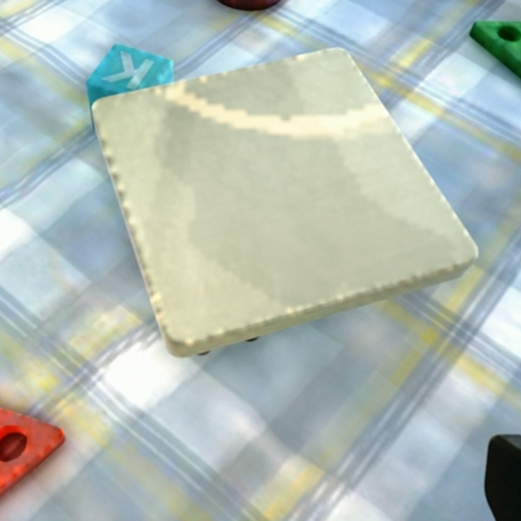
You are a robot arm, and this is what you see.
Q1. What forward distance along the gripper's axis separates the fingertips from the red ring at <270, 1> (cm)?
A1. 28 centimeters

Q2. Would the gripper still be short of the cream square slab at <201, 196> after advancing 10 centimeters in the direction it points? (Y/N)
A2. Y

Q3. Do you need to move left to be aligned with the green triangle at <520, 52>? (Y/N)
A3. N

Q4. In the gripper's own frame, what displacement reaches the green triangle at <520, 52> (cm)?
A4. 17 centimeters right / 8 centimeters up / 25 centimeters forward

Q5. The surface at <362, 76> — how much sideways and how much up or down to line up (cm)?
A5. 7 centimeters right / 7 centimeters up

